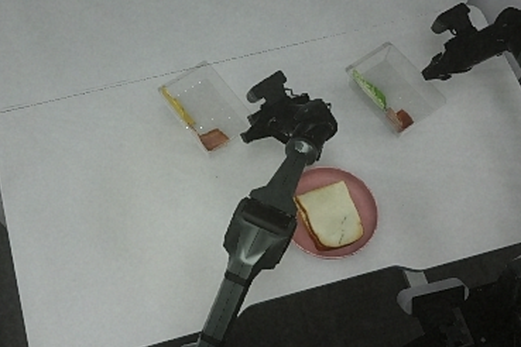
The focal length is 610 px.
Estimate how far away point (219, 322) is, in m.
0.954
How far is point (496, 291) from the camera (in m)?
1.136
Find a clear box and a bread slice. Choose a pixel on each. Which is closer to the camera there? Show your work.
Clear box: at (232, 113), depth: about 138.6 cm
Bread slice: at (346, 227), depth: about 125.4 cm
Depths: 125.4 < 138.6
Closer: bread slice
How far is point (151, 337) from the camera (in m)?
1.216
